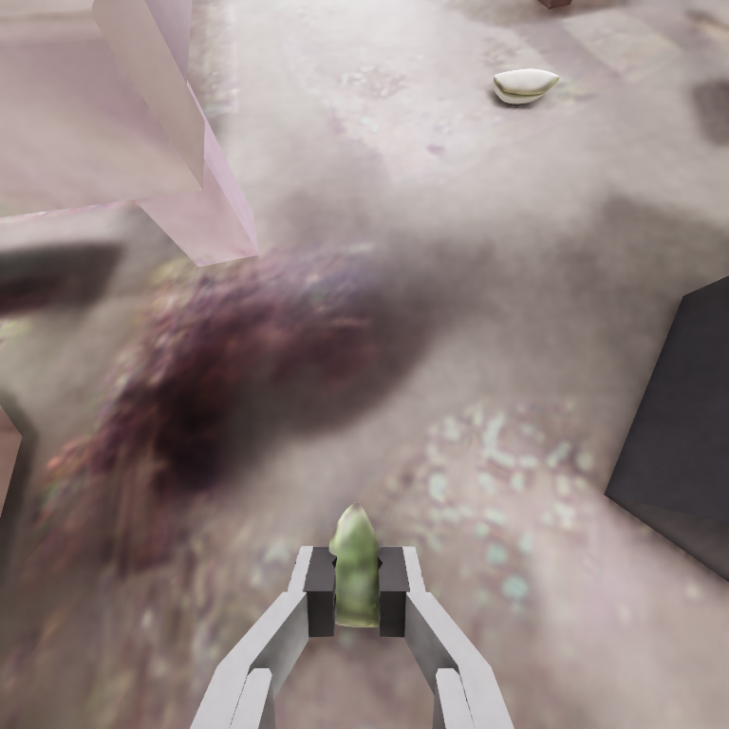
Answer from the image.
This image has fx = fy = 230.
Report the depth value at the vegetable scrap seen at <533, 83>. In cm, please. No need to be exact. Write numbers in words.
Twenty centimetres.
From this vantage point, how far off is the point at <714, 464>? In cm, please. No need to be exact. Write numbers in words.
Eight centimetres.
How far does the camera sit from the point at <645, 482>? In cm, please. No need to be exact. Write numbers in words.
Ten centimetres.
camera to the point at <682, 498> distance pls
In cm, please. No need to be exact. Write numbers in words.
Eight centimetres.
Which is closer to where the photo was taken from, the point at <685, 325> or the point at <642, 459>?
The point at <642, 459>.
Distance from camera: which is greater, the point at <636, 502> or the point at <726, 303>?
The point at <726, 303>.
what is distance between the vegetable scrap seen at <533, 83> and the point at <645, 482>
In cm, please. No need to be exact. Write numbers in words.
Thirty-one centimetres.
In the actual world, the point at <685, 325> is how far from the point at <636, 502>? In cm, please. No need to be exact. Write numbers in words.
Eleven centimetres.
